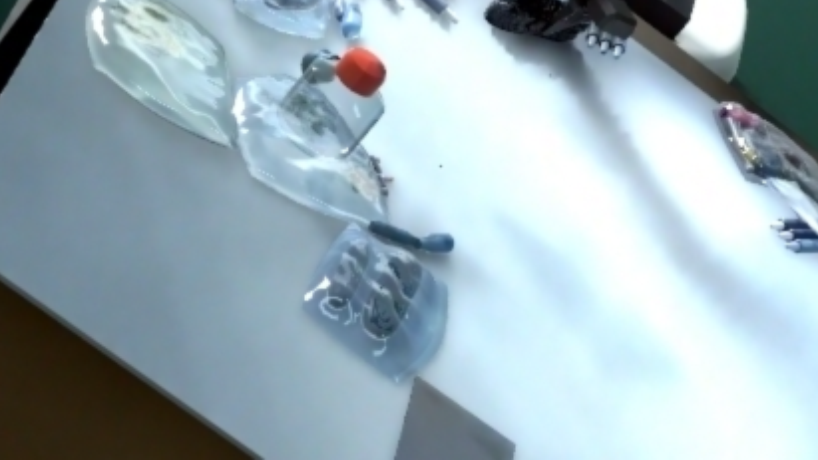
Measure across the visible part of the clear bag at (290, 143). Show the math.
Real size ≈ 20.1 cm
Edge pixels: (234, 89), (372, 220)
Apparent size = √((372 − 234)² + (220 − 89)²) = 190 px
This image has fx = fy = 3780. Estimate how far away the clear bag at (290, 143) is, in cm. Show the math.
Depth = focal length × real size / apparent size = 3780 × 20.1 / 190 = 399.9 cm
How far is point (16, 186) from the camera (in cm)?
363.0
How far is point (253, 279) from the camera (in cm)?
375.6
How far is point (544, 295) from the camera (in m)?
4.067
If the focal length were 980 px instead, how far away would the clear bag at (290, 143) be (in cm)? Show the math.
Depth = focal length × real size / apparent size = 980 × 20.1 / 190 = 103.7 cm
